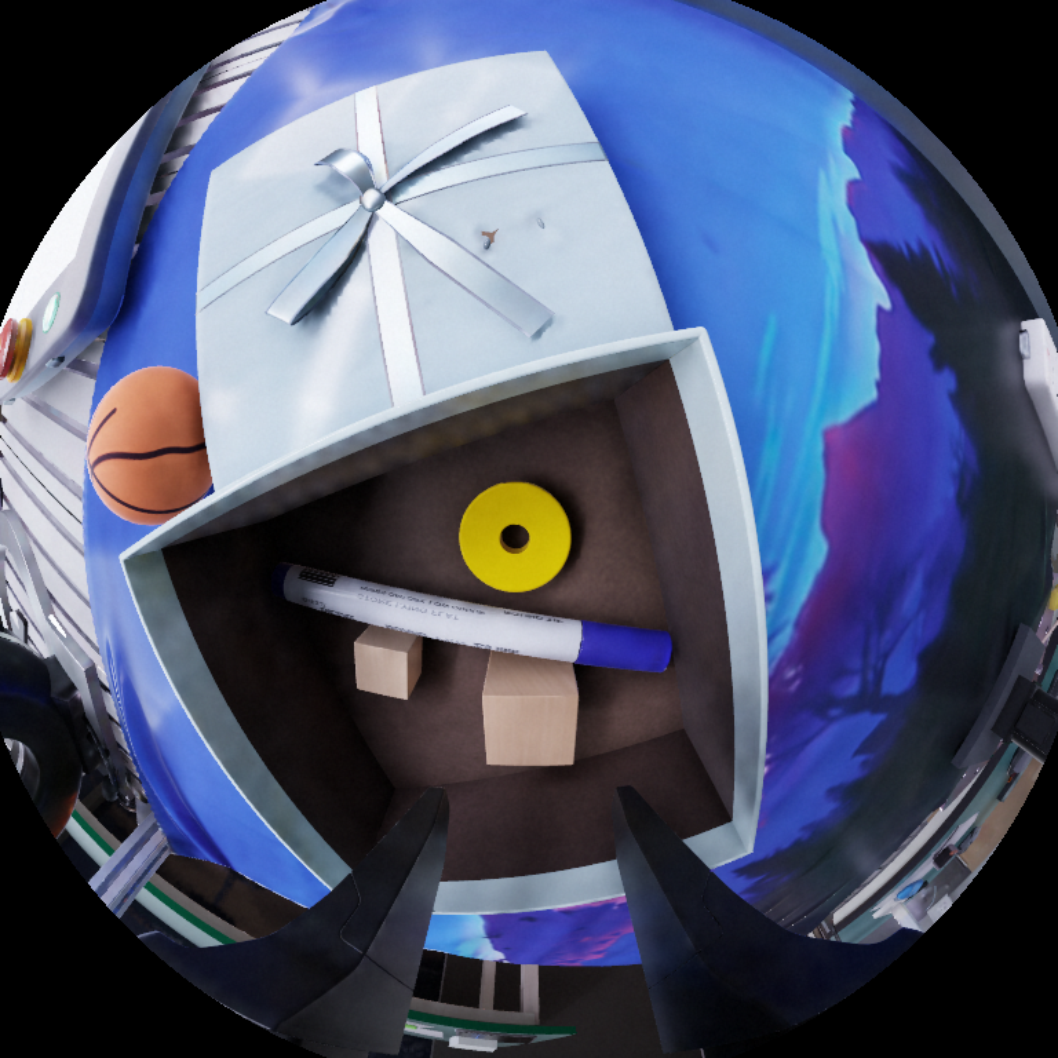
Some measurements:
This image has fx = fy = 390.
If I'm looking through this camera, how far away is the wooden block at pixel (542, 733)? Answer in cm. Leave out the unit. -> 11.2
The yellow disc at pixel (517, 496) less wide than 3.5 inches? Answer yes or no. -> yes
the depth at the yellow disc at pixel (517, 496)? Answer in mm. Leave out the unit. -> 122
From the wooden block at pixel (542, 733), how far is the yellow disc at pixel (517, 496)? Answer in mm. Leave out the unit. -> 76
